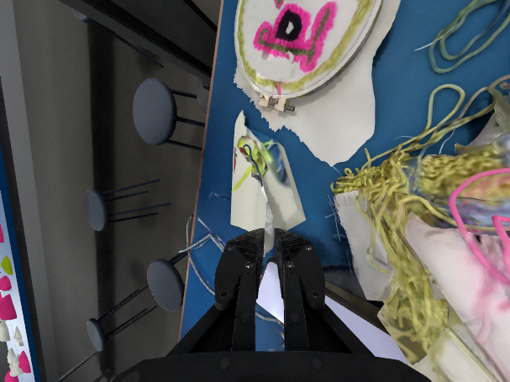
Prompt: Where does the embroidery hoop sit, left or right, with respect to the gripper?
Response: Right.

